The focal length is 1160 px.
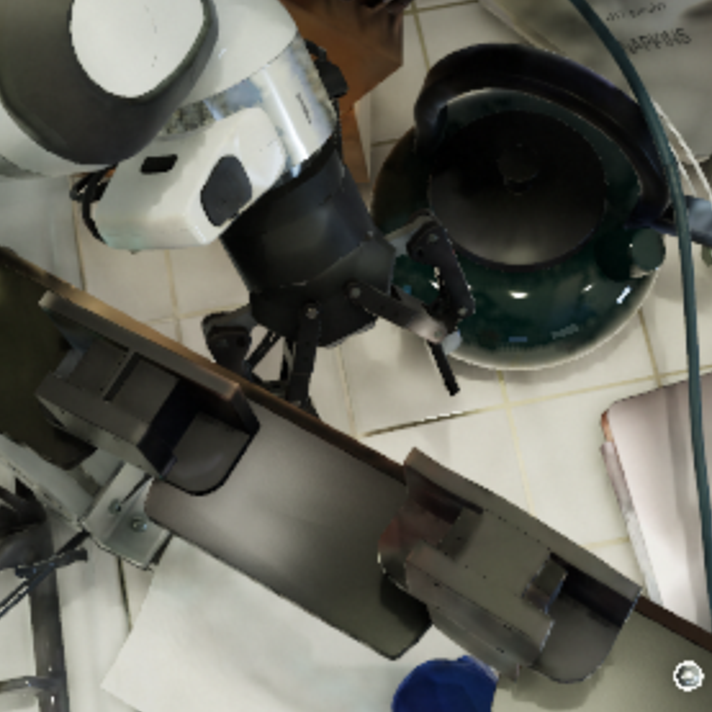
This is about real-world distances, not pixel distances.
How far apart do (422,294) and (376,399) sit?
0.305 feet

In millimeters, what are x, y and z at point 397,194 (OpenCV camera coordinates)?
(29, -106, 808)

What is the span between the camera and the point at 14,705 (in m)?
0.81

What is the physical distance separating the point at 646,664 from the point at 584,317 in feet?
1.08

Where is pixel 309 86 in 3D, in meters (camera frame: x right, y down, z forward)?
(-0.020, -0.123, 0.576)

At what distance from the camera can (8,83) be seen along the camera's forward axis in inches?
18.02

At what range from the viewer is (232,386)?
0.51 meters

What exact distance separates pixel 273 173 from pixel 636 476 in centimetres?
34.7

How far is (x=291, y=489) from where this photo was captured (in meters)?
0.53

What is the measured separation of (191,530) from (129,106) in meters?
0.18

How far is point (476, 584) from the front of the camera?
1.361ft

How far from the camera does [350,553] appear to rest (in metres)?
0.52

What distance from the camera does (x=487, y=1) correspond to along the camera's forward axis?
0.95 m

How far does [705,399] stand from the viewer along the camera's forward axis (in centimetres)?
76.2

